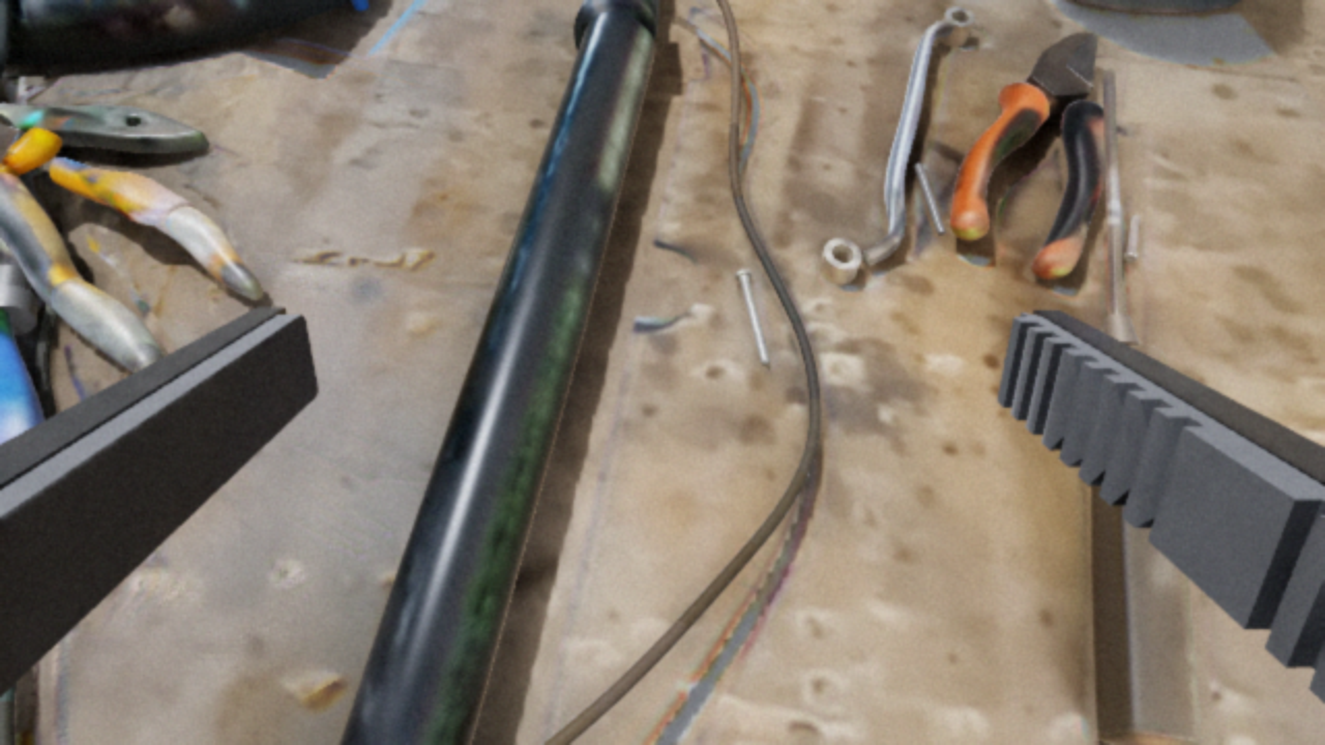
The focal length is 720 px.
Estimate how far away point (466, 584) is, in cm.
20.9
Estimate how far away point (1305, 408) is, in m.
0.29
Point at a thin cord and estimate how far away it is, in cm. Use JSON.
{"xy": [568, 729], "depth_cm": 19.1}
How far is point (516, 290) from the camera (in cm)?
25.8
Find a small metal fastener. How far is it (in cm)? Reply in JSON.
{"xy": [762, 350], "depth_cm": 28.5}
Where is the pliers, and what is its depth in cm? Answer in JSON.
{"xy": [36, 239], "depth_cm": 27.3}
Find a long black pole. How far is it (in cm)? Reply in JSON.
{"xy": [413, 652], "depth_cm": 19.8}
